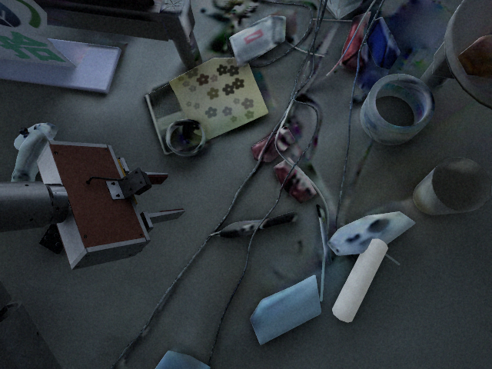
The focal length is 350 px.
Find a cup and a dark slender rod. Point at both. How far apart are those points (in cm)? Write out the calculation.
Cup: pixel (455, 195), depth ≈ 53.5 cm
Dark slender rod: pixel (232, 232), depth ≈ 54.4 cm
Offset across the image ≈ 34.6 cm
Depth offset = 54.4 - 53.5 = 0.9 cm
Distance = √(offset across the image² + depth offset²) = √(34.6² + 0.9²) = 34.6 cm
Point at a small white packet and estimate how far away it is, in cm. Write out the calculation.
Position in the image: (271, 31)
Opposite edges: (233, 53), (285, 22)
Apparent size = √((285 - 233)² + (53 - 22)²) = 61 px
Physical size ≈ 11.1 cm
Distance from the camera = focal length · physical size / apparent size = 350 · 11.1 / 61 = 63.7 cm
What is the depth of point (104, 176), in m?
0.446
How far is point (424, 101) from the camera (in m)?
0.545
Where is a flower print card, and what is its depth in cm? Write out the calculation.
Position in the image: (230, 107)
Opposite edges: (183, 111), (255, 79)
Apparent size = √((255 - 183)² + (111 - 79)²) = 79 px
Physical size ≈ 13.7 cm
Distance from the camera = focal length · physical size / apparent size = 350 · 13.7 / 79 = 60.7 cm
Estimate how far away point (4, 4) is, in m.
0.483
